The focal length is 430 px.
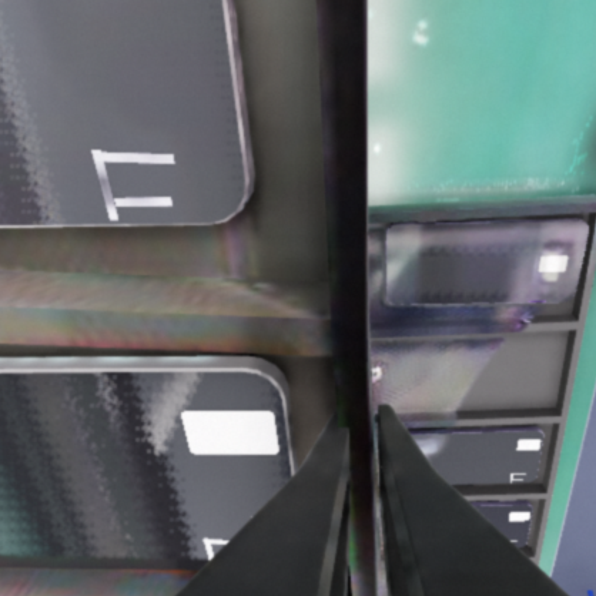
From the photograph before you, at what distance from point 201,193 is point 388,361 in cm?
34.7

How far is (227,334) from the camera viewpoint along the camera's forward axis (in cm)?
8.7

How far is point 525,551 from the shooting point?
1.655 feet

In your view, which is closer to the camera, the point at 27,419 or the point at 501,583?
the point at 501,583

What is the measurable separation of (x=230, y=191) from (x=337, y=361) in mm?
39

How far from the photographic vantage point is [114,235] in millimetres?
99

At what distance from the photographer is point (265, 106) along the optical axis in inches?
3.14

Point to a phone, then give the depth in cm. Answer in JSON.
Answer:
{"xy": [481, 247], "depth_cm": 32.8}

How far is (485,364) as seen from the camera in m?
0.391

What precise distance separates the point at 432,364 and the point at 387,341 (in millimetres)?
51

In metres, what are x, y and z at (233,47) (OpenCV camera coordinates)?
(-0.010, -0.042, 0.069)

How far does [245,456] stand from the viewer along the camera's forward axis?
0.378 feet

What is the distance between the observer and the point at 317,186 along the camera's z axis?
0.086 metres

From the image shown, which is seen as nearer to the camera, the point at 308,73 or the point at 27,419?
the point at 308,73

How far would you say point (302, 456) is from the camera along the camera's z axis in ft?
0.406

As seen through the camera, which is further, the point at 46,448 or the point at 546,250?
the point at 546,250

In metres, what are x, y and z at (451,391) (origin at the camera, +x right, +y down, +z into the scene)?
(0.152, 0.090, 0.411)
